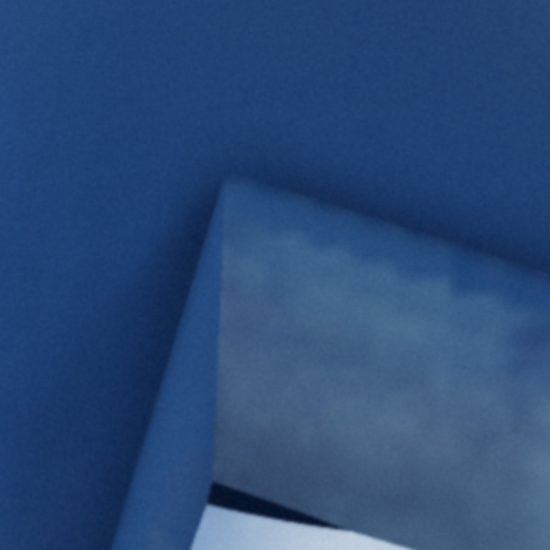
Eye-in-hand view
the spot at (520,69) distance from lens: 0.048 m.
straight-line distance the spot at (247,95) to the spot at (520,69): 0.012 m.
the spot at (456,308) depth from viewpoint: 0.036 m.
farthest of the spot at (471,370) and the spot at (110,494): The spot at (110,494).
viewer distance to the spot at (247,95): 0.048 m.
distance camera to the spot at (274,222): 0.040 m.
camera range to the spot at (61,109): 0.048 m.
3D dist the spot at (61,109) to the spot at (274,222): 0.013 m.
